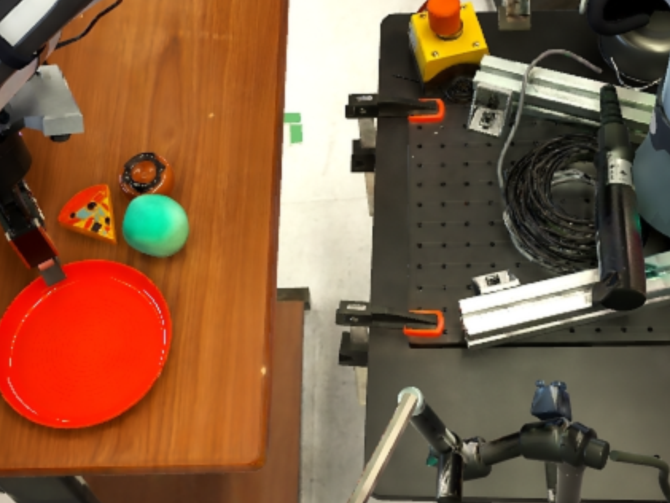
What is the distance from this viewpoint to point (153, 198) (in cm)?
124.7

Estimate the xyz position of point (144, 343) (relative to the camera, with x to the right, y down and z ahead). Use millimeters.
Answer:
(-192, 92, 1227)

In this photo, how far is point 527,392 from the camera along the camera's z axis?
121.0cm

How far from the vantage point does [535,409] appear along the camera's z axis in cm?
95.1

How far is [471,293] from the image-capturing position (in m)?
1.26

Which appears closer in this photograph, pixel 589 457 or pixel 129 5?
pixel 589 457

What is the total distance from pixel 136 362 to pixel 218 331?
8.7 centimetres

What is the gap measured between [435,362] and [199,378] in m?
0.24

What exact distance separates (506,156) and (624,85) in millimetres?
166

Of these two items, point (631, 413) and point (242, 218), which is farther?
point (242, 218)

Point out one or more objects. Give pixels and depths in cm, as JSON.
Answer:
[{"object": "green ball", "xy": [167, 234], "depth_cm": 123.5}, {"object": "toy pizza slice", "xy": [91, 220], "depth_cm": 129.0}, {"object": "black cylinder", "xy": [611, 171], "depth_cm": 122.8}, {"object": "red plate", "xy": [91, 352], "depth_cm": 122.5}, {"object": "yellow stop button box", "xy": [444, 45], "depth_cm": 136.2}]

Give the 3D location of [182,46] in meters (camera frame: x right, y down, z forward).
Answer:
(-0.177, -0.237, 1.415)

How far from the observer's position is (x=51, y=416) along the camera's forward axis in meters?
1.20

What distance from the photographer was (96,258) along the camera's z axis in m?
1.28

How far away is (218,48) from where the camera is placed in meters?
1.41

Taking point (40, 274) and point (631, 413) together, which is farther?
point (40, 274)

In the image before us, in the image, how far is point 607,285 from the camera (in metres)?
1.16

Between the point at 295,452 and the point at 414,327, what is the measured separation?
0.71 meters
